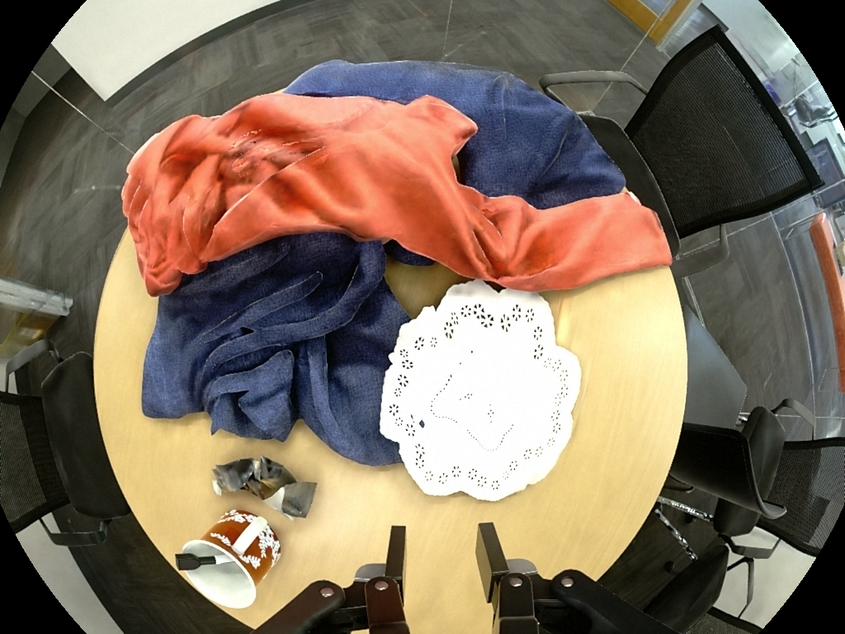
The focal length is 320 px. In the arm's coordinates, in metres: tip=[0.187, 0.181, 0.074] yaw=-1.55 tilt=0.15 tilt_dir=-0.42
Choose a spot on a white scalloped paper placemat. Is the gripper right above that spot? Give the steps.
White scalloped paper placemat: pixel (499, 365)
Spot straight below the gripper: (420, 449)
Gap right in the picture ≈ 0.083 m
Gap up in the picture ≈ 0.084 m
Picture right, in the arm's axes = (cos(yaw), sin(yaw)) = (cos(-1.55), sin(-1.55)) = (0.021, -1.000)
Picture up, in the arm's axes = (-sin(yaw), cos(yaw)) = (1.000, 0.021)
Move = gap right · picture right + gap up · picture up = 0.083 · (0.021, -1.000) + 0.084 · (1.000, 0.021) = (0.086, -0.081) m
Target = tip + move = (0.187, 0.181) + (0.086, -0.081) = (0.273, 0.100) m
Length of the move = √(0.086² + (-0.081)²) = 0.118 m
Lined up (within 0.02 m)? 0.118 ≥ 0.02, so no
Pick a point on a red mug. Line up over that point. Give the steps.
Red mug: pixel (255, 557)
Spot straight below the gripper: (420, 449)
Gap right in the picture ≈ -0.178 m
Gap up in the picture ≈ -0.130 m
Picture right, in the arm's axes = (cos(yaw), sin(yaw)) = (cos(-1.55), sin(-1.55)) = (0.021, -1.000)
Picture up, in the arm's axes = (-sin(yaw), cos(yaw)) = (1.000, 0.021)
Move = gap right · picture right + gap up · picture up = -0.178 · (0.021, -1.000) + (-0.130) · (1.000, 0.021) = (-0.134, 0.175) m
Target = tip + move = (0.187, 0.181) + (-0.134, 0.175) = (0.053, 0.356) m
Length of the move = √((-0.134)² + 0.175²) = 0.220 m
Lined up before moving (within 0.02 m)? 0.220 ≥ 0.02, so no
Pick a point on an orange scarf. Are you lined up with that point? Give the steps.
Orange scarf: pixel (265, 188)
Spot straight below the gripper: (420, 449)
Gap right in the picture ≈ -0.149 m
Gap up in the picture ≈ 0.240 m
Picture right, in the arm's axes = (cos(yaw), sin(yaw)) = (cos(-1.55), sin(-1.55)) = (0.021, -1.000)
Picture up, in the arm's axes = (-sin(yaw), cos(yaw)) = (1.000, 0.021)
Move = gap right · picture right + gap up · picture up = -0.149 · (0.021, -1.000) + 0.240 · (1.000, 0.021) = (0.237, 0.154) m
Target = tip + move = (0.187, 0.181) + (0.237, 0.154) = (0.424, 0.335) m
Length of the move = √(0.237² + 0.154²) = 0.283 m
Lined up (within 0.02 m)? 0.283 ≥ 0.02, so no
